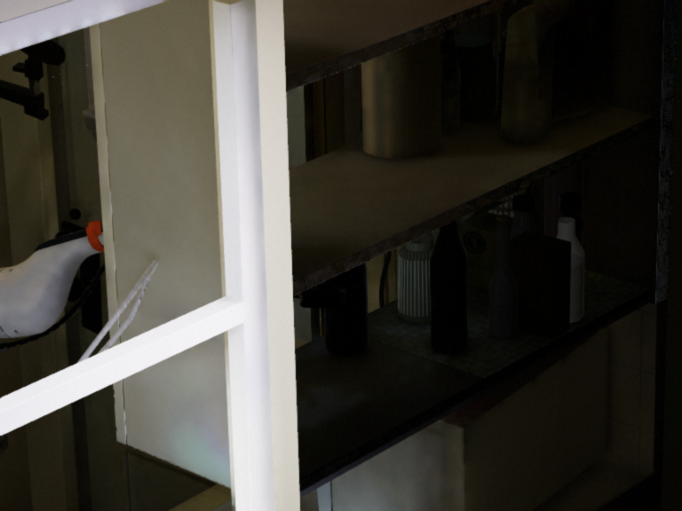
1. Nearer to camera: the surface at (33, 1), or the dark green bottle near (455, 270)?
the surface at (33, 1)
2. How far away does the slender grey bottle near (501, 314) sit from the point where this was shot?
12.4 feet
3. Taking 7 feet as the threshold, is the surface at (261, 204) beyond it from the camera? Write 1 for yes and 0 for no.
1
